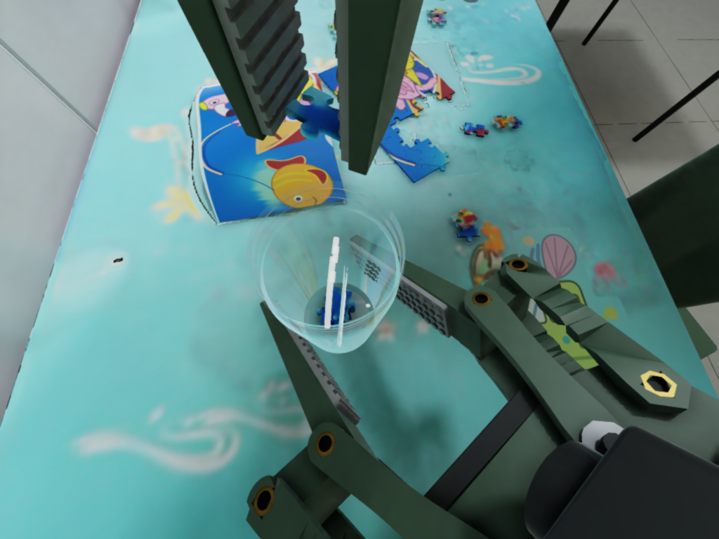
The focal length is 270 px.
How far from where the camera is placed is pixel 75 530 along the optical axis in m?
0.145

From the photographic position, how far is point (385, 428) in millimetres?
166

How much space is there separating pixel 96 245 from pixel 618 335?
0.294 metres

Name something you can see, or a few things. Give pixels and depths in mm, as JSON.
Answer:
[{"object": "partly built jigsaw puzzle", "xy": [414, 77], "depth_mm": 267}, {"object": "clear plastic tube", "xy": [284, 245], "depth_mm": 108}]

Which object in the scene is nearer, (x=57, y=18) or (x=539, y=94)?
(x=57, y=18)

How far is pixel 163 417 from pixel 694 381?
0.348 metres

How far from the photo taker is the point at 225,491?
0.501 ft

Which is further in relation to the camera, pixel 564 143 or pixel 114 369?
pixel 564 143

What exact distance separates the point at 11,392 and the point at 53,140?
17.5 centimetres

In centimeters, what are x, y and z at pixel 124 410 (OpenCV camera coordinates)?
(-14.3, 8.6, 16.4)

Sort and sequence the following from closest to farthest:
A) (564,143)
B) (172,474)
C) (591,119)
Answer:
(172,474), (564,143), (591,119)

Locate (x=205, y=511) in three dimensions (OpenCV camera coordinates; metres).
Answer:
(-0.086, 0.135, 0.149)

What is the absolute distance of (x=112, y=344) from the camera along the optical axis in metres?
0.176

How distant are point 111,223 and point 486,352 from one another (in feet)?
0.877

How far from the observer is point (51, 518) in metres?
0.146

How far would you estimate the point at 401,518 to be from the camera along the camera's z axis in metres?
0.060

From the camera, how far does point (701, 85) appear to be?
3.296ft

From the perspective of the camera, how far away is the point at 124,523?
0.146 m
